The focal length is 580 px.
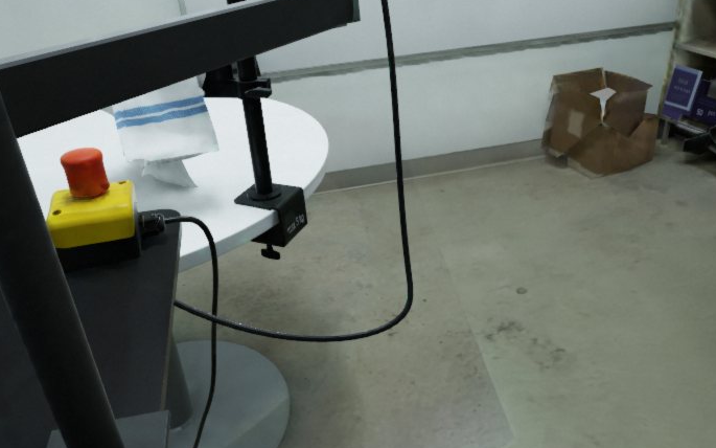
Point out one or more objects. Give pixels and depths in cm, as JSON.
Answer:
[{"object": "black stand", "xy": [294, 214], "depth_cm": 92.7}, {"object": "red emergency stop button", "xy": [85, 180], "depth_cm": 53.6}]

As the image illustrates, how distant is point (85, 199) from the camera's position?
54.8 cm

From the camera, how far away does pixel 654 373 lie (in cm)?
150.8

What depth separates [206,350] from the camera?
1.665 metres

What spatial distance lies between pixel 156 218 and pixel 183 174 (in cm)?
39.6

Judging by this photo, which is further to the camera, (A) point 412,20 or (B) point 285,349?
(A) point 412,20

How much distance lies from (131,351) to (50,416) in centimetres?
7.2

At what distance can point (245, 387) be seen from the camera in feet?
5.003

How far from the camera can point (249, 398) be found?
1.492 metres

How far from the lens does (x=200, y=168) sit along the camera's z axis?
41.37 inches

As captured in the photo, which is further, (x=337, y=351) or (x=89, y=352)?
(x=337, y=351)

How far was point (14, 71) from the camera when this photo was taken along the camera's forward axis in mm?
241

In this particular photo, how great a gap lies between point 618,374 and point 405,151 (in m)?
1.355

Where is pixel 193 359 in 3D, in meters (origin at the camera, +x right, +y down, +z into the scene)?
(-0.466, 0.384, 1.631)

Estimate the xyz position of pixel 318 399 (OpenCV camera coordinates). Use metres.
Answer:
(-0.103, 0.450, 1.484)

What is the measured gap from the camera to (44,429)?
14.90 inches

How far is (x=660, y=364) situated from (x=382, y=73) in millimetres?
1471

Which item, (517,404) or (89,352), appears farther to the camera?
(517,404)
